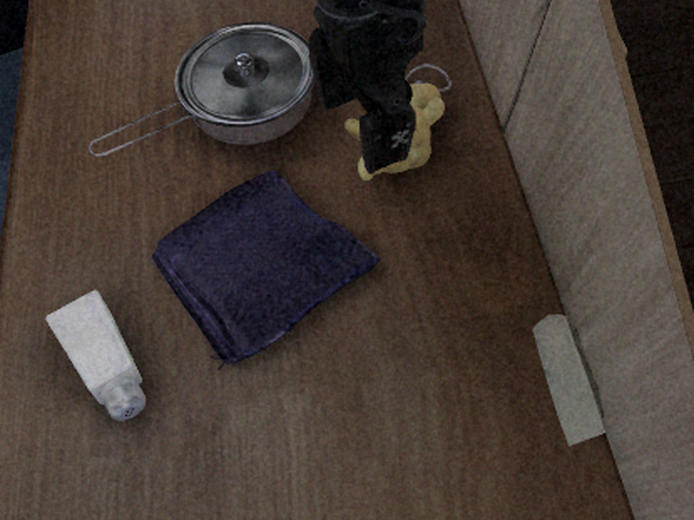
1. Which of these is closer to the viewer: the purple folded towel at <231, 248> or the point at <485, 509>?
point at <485, 509>
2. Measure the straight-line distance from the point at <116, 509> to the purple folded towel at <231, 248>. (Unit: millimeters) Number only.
171
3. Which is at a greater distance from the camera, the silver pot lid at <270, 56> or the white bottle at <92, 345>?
silver pot lid
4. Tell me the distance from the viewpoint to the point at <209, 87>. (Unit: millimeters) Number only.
564
